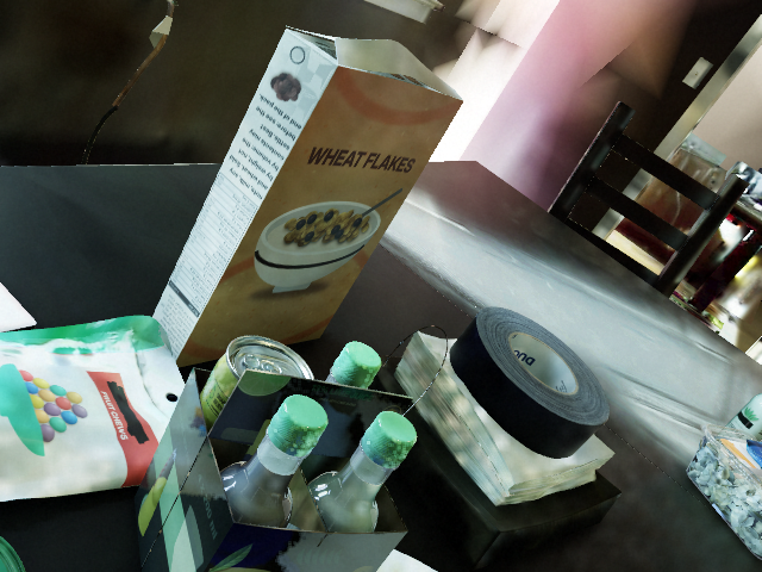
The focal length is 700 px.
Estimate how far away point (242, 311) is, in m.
0.60
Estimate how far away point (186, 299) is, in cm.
57.0
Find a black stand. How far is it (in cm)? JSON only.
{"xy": [450, 503], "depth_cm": 59.0}
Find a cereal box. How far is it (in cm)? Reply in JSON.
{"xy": [356, 134], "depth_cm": 54.3}
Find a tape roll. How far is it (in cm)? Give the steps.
Pixel: (487, 360)
Endpoints: (470, 322), (587, 439)
Size in pixels = √((587 − 470)² + (439 − 322)²) = 165 px
Real size ≈ 14.7 cm
Distance = focal length × real size ÷ size in pixels = 700 × 14.7 ÷ 165 = 62.4 cm
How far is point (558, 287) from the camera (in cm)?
133.2
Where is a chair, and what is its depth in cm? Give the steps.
Pixel: (569, 194)
Endpoints: (582, 156), (709, 241)
Size in pixels = √((709 − 582)² + (241 − 156)²) = 153 px
Real size ≈ 40.8 cm
Distance = focal length × real size ÷ size in pixels = 700 × 40.8 ÷ 153 = 186.7 cm
